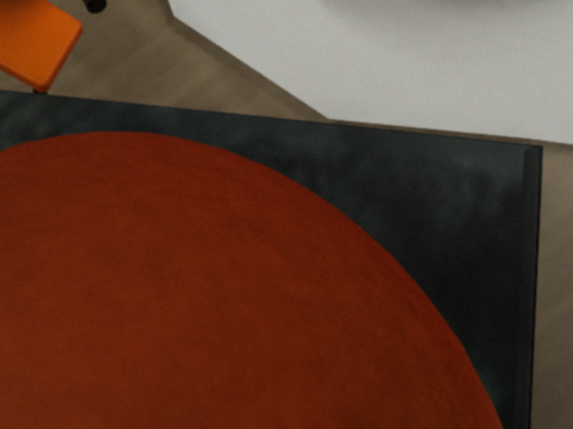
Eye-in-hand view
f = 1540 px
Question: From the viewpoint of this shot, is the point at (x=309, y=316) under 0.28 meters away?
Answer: yes

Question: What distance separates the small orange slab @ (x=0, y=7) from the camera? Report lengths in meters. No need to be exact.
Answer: Close to 0.32 meters.

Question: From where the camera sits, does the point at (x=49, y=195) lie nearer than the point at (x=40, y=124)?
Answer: yes

